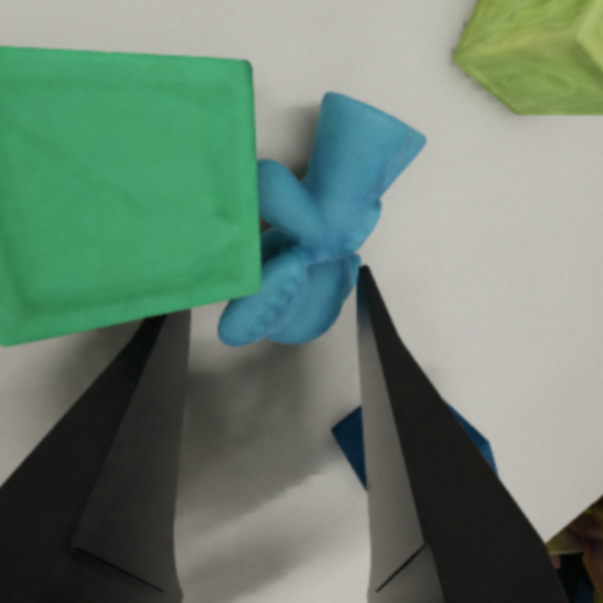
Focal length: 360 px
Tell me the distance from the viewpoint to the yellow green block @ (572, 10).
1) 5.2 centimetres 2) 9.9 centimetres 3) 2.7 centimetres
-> 2)
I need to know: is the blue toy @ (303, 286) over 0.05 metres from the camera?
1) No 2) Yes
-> 2)
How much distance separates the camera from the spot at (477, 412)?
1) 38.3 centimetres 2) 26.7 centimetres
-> 2)
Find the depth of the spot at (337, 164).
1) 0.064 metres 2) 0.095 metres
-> 2)
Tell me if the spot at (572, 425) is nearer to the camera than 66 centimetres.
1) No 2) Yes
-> 2)
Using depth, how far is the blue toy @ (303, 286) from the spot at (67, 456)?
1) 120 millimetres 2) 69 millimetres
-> 2)
